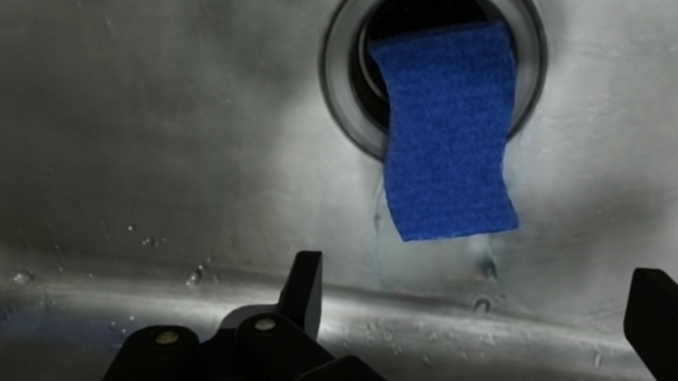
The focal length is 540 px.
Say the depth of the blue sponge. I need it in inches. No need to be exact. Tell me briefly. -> Roughly 11in from the viewpoint.
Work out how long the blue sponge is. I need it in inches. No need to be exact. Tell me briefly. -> 4in.
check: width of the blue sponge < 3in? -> yes
